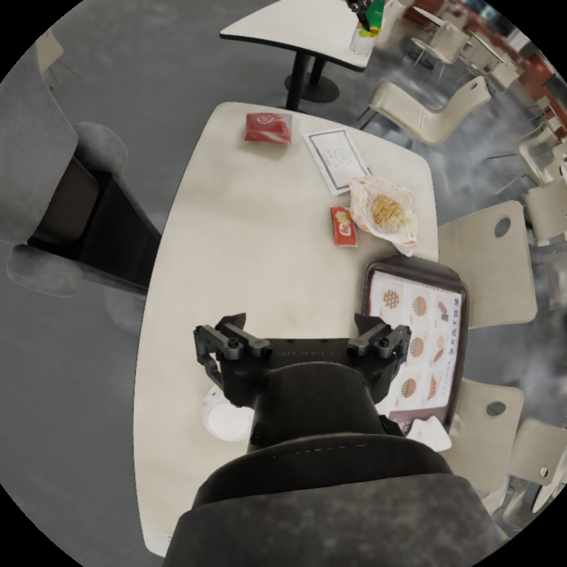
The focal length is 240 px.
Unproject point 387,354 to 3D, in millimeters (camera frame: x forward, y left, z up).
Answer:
(109, -53, -36)

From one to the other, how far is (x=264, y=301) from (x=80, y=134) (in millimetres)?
423

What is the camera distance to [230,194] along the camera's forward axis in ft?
1.433

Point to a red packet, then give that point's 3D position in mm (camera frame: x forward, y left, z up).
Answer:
[348,232], at (438, -125, 96)

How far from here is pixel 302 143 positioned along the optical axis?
1.559 ft

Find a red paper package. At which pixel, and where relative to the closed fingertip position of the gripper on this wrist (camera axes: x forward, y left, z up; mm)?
[260, 128], offset (197, 63, 352)

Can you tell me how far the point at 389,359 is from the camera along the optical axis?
0.360 ft

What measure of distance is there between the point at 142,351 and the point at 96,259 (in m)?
0.185

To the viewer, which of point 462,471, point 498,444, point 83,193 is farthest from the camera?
point 462,471

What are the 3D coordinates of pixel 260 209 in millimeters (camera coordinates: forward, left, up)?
(438, 44, 141)

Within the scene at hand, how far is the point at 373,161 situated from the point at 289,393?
1.873 ft

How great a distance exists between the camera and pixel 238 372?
10.4 cm

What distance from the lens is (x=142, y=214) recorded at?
500 mm

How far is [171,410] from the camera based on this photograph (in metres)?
0.360

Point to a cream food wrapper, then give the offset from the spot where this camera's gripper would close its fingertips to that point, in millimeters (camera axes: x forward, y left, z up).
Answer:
(393, 193), offset (180, -200, 202)

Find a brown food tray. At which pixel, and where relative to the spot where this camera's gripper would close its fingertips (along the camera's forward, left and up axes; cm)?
(434, 275), offset (20.5, -30.3, 4.3)

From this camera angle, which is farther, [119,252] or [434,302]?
[434,302]

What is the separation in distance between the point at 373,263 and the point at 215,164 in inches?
14.76

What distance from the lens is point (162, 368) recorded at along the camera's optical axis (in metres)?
0.372

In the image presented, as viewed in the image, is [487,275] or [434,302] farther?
[487,275]

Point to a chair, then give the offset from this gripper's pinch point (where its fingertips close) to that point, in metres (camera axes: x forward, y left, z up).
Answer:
(419, 117), offset (0.757, -0.770, 0.983)

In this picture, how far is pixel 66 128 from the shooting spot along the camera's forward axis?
15.8 centimetres
